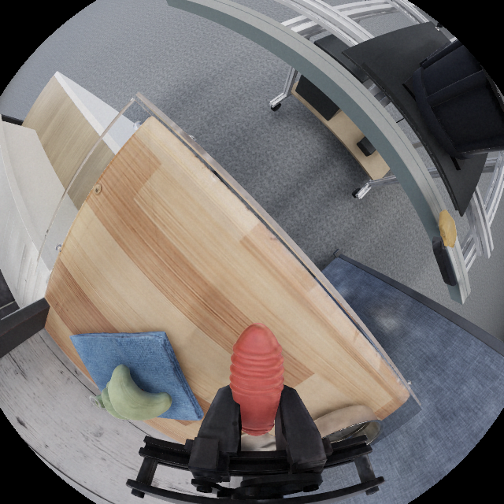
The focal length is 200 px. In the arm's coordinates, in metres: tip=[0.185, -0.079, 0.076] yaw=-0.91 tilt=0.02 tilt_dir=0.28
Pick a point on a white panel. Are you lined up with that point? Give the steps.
White panel: pixel (100, 124)
Going straight down, the gripper lands at: (254, 350)
Gap right in the picture: about -0.231 m
Gap up in the picture: about 0.245 m
Picture right, in the arm's axes = (cos(yaw), sin(yaw)) = (cos(-0.91), sin(-0.91)) = (0.614, -0.790)
Picture up, in the arm's axes = (-sin(yaw), cos(yaw)) = (0.790, 0.614)
Move = gap right * picture right + gap up * picture up = -0.231 * (0.614, -0.790) + 0.245 * (0.790, 0.614) = (0.052, 0.333) m
Target = tip + move = (0.185, -0.079) + (0.052, 0.333) = (0.237, 0.254) m
Distance to move = sqrt(0.052^2 + 0.333^2) = 0.337 m
Lined up (within 0.02 m)? 0.337 >= 0.02, so no
